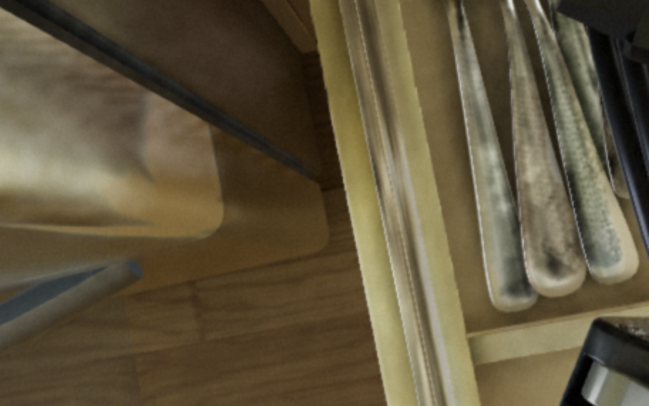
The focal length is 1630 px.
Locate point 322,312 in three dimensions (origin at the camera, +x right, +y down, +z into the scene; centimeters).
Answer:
(-0.2, 9.8, 146.6)

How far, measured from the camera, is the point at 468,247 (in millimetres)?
661

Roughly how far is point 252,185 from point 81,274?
12.8 cm

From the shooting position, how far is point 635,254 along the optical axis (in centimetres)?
65.3

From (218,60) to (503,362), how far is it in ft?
0.962

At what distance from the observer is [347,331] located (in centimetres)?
146.4

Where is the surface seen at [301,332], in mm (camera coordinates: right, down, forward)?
(-21, 116, 1467)

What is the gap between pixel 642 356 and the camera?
34.7cm

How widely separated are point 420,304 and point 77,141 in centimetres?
17.1

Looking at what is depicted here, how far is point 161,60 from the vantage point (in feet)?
2.262

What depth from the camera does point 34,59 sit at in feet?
1.520

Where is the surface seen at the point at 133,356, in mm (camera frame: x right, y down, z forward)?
(-174, 140, 1480)

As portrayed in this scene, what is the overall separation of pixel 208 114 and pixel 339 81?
245mm

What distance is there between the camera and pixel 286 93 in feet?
4.127

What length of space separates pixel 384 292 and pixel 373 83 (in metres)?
0.079

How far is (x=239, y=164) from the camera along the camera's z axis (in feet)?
2.898

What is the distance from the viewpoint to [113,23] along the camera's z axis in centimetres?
59.5
